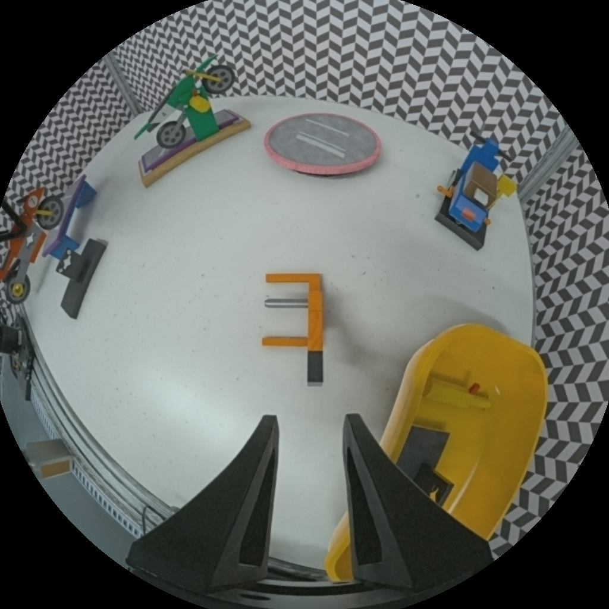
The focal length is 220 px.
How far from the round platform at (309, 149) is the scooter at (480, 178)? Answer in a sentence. Taking depth into account, the scooter at (480, 178) and the round platform at (309, 149) are 19.8 cm apart.
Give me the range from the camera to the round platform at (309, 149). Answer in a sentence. The z-distance from the camera to the round platform at (309, 149) is 22.6 cm.
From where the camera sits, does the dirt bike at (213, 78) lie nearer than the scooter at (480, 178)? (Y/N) N.
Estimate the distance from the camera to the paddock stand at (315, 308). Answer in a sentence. The estimated depth of the paddock stand at (315, 308) from the camera is 15.6 cm.
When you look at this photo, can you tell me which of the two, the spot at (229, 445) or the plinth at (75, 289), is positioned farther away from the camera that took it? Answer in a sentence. Checking the spot at (229, 445) against the plinth at (75, 289), the farther from the camera turns out to be the plinth at (75, 289).
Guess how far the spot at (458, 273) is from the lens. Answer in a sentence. The spot at (458, 273) has a depth from the camera of 20.2 cm.
